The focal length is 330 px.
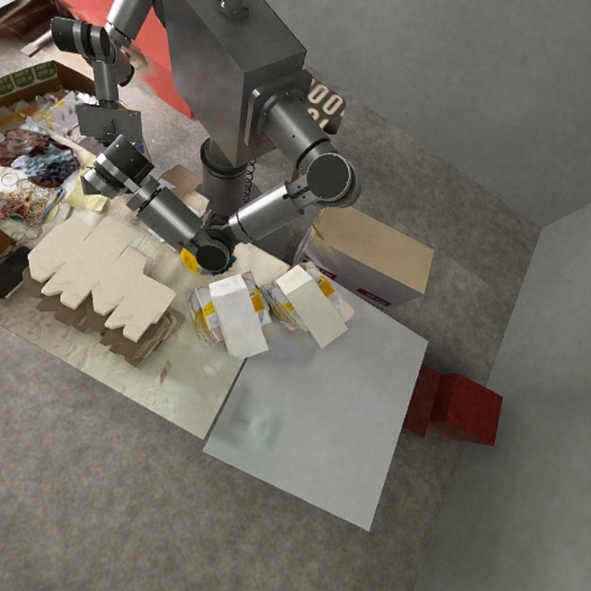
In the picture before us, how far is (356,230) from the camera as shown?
1224 mm

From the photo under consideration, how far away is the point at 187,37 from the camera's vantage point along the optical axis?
29.51 inches

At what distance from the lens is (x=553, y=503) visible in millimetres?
1418

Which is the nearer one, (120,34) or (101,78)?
(101,78)

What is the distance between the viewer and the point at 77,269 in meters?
0.887

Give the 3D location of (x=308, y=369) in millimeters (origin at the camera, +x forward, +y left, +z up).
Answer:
(1105, -43, -247)

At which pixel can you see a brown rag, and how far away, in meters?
(13, 141), 1.082 meters

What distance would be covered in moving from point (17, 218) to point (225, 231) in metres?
0.749

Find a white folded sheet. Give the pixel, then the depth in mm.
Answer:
(228, 311), 991 mm

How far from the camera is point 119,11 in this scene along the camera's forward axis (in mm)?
910

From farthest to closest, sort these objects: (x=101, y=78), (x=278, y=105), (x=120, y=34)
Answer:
(x=120, y=34) → (x=101, y=78) → (x=278, y=105)

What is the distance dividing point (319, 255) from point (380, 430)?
0.640m

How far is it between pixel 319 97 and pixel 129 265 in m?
1.426

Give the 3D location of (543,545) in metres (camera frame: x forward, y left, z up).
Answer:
(1.357, -0.981, -0.991)

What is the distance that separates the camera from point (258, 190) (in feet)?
5.849

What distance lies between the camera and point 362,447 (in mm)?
1073

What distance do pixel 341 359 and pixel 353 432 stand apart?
0.230 m

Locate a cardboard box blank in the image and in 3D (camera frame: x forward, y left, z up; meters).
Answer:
(83, 264), at (0.894, 0.573, 0.081)

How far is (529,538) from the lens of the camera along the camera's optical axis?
1.414 meters

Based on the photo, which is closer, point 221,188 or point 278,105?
point 278,105
